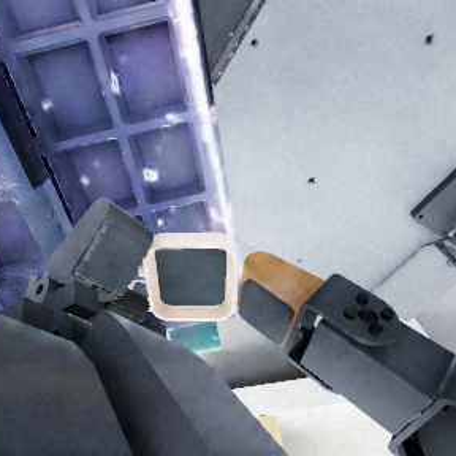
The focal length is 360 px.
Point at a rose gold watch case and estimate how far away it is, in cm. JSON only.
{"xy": [209, 262], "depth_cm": 14.8}
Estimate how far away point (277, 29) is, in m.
0.47
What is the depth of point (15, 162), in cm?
24.8
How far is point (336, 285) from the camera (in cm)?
12.5
